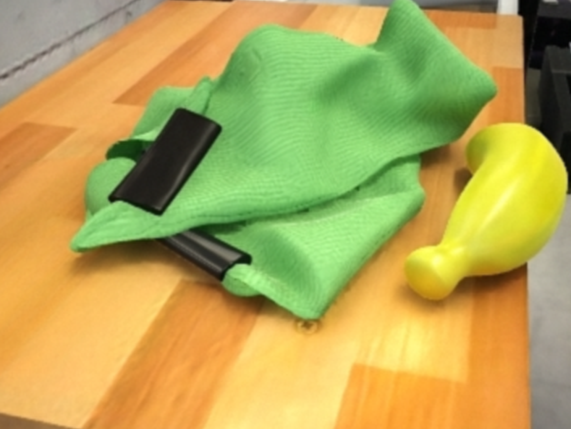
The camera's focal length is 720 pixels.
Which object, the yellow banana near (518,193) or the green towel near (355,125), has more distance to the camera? green towel
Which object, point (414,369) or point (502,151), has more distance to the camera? point (502,151)
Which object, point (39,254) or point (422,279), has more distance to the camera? point (39,254)
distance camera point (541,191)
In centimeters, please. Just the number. 22.0
